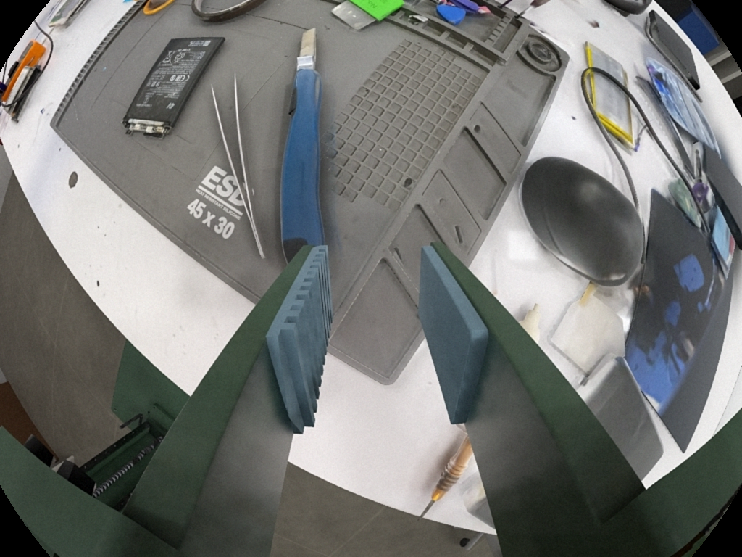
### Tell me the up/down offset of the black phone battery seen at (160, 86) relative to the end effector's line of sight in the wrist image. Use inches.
You need 4.4 in up.

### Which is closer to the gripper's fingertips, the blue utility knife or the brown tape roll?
It would be the blue utility knife.

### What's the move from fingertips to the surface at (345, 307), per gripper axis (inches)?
0.5 in to the left, 1.6 in down and 2.3 in forward in the gripper frame.

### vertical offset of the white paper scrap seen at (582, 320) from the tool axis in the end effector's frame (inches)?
Around 2.1 in down, I think.

